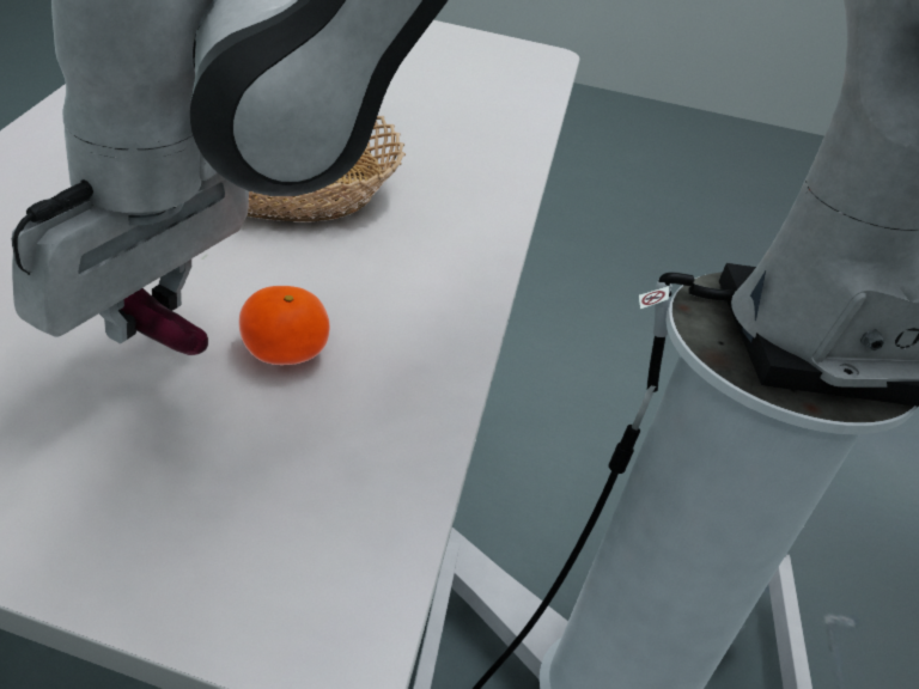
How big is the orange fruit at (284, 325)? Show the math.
True size: about 7.4 cm
Edge pixels: (239, 325), (330, 325)
Size in pixels = 330 - 239 = 91 px
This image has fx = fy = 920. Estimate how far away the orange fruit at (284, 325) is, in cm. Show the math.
Depth = focal length * true size / size in pixels = 920 * 7.4 / 91 = 74.8 cm
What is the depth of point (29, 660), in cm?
134.5
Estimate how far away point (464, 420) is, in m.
0.738
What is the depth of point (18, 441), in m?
0.667
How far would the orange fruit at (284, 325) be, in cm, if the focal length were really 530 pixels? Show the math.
Depth = focal length * true size / size in pixels = 530 * 7.4 / 91 = 43.1 cm
